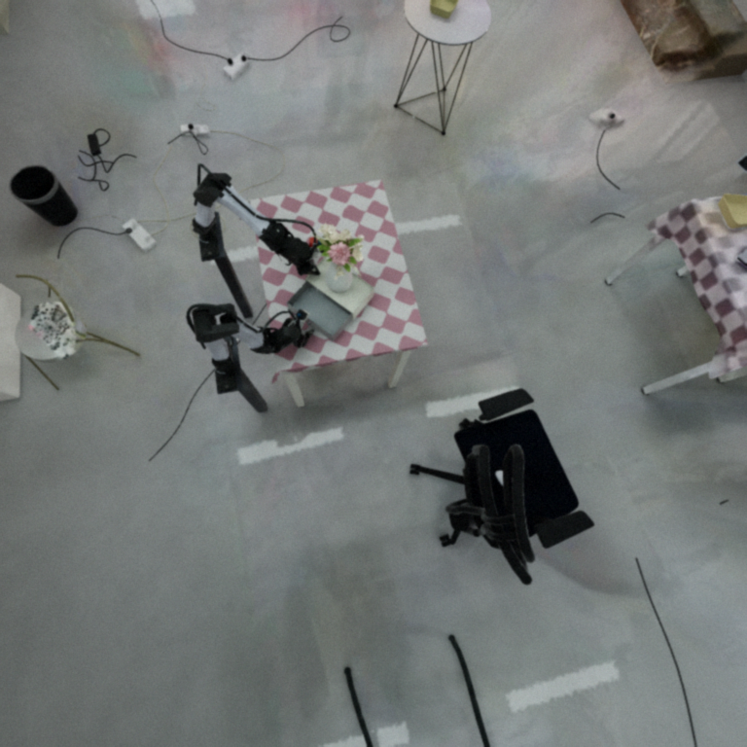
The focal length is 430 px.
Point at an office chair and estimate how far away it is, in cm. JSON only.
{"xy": [540, 500], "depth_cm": 189.4}
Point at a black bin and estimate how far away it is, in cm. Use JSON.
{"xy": [53, 206], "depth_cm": 251.0}
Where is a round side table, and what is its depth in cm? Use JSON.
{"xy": [441, 31], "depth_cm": 245.2}
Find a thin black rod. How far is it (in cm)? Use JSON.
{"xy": [465, 667], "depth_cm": 207.1}
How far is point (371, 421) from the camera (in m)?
2.44
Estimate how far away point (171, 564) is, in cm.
216.6
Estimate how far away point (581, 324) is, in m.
2.71
